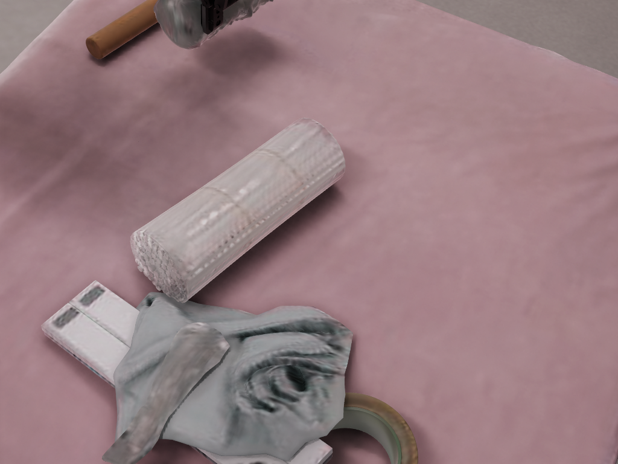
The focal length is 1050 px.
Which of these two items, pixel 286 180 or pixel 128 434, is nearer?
pixel 128 434

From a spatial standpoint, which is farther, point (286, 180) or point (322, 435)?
point (286, 180)

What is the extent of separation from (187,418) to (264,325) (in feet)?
0.40

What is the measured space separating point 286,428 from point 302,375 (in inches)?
2.27

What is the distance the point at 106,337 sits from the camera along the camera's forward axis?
2.989 feet

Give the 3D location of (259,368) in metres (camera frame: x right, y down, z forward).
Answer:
(-0.042, 0.115, 0.877)

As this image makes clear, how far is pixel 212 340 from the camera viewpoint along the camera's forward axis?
89.5 centimetres

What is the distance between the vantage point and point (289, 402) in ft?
2.78

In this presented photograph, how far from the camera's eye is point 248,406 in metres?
0.84

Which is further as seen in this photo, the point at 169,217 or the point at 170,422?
the point at 169,217

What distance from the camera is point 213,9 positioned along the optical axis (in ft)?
3.39

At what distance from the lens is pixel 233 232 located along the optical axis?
95.3 cm

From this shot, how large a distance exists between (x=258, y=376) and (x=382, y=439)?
0.12m

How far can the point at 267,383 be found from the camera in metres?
0.86

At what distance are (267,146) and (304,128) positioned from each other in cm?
4.2

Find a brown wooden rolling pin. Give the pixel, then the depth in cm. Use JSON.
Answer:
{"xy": [135, 22], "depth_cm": 115.3}

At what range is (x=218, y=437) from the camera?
0.83 metres

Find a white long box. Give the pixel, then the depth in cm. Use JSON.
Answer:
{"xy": [75, 327], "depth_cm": 91.9}

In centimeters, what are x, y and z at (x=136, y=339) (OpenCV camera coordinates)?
(-14.8, 9.3, 90.0)
